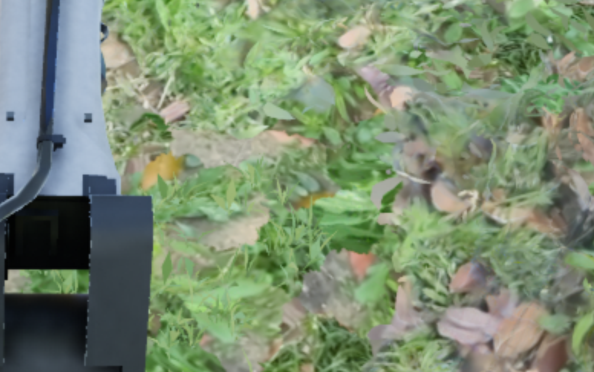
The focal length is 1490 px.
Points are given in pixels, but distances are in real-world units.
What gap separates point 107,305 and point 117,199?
4.5cm

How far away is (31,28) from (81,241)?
4.02 inches

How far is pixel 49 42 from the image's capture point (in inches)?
26.13

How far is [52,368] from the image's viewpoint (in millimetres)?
649

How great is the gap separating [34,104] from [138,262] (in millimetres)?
88

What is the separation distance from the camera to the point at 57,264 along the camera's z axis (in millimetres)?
668

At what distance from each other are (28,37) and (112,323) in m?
0.139

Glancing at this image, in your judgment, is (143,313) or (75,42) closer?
(143,313)

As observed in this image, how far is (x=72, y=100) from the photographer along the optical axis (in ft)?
2.155

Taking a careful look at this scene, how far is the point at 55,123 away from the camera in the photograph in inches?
25.48

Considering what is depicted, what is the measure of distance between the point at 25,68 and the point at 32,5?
3.6cm

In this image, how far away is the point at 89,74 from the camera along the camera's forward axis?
66.8 cm

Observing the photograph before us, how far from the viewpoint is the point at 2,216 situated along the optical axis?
1.913 feet

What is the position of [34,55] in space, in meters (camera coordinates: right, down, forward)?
(-0.118, -0.059, 0.667)

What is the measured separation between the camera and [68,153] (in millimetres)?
639

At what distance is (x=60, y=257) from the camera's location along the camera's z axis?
2.179ft

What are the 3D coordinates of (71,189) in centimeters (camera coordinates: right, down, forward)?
(-9.6, 0.1, 62.9)

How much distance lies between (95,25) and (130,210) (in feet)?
0.359

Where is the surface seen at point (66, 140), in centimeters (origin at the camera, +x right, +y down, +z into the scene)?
(-10.0, -2.0, 64.3)
